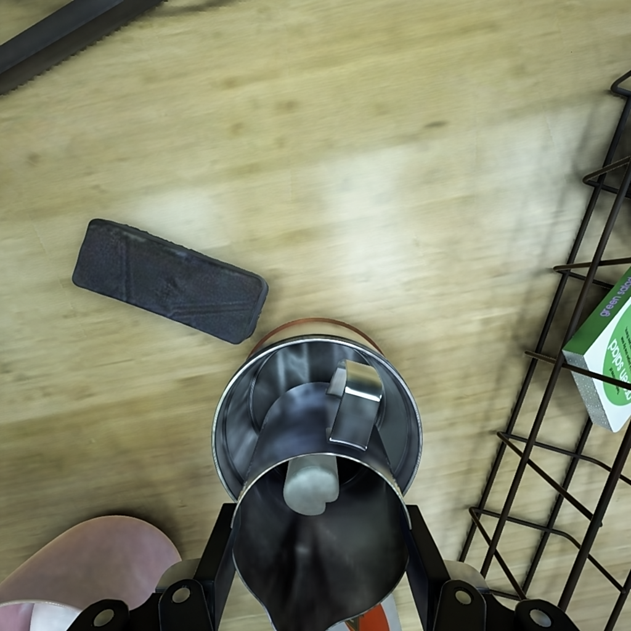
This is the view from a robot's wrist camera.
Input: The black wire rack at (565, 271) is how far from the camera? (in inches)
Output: About 9.9 in.
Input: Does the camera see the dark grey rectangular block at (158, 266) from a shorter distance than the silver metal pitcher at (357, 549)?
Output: No.
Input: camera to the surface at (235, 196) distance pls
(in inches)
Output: About 9.9 in.
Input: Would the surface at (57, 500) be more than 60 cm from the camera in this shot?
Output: No.
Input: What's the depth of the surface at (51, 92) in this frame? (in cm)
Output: About 24.3 cm.
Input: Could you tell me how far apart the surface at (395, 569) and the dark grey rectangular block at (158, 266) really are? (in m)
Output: About 0.214 m.
